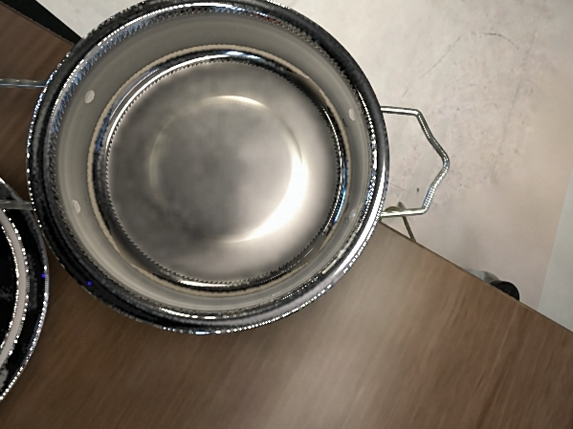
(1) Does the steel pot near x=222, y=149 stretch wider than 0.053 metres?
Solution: yes
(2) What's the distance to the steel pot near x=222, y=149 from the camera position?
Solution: 0.140 metres
